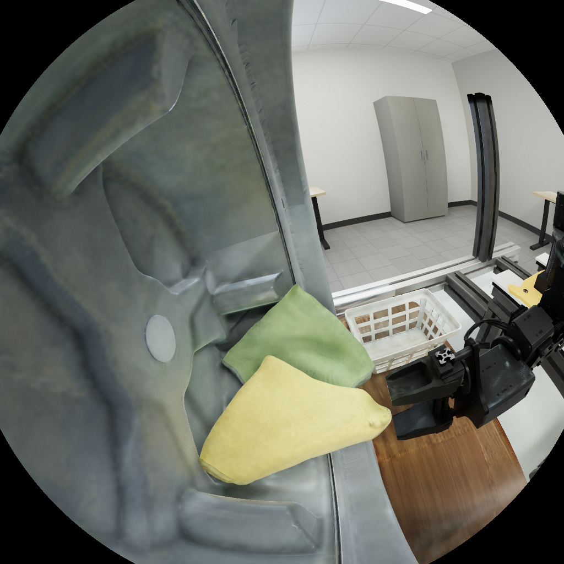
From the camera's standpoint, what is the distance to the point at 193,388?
140 mm

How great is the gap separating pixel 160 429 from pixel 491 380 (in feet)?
0.659

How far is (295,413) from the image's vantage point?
0.128 metres

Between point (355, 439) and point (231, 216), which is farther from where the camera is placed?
point (231, 216)

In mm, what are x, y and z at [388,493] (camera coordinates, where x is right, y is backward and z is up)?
(110, -132, -219)

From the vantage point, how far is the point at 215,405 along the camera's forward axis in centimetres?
16.3

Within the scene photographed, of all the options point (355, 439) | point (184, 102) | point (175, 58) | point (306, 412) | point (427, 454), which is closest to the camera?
point (175, 58)

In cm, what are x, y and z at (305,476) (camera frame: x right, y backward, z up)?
(1.6, -10.3, -12.8)

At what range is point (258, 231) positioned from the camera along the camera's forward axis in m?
0.189

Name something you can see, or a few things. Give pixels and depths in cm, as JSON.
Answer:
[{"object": "yellow cloth", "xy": [277, 412], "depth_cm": 12.4}, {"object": "white basket", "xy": [386, 346], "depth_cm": 30.3}, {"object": "washing machine", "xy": [253, 75], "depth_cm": 7.9}]

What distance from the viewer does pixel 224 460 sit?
3.67 inches

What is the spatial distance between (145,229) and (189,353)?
0.090 meters

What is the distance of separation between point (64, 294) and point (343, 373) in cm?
18.3

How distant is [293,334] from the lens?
0.615ft

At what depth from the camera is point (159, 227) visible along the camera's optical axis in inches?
5.80

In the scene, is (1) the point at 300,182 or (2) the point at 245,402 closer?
(2) the point at 245,402

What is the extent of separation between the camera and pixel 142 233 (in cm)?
12.6
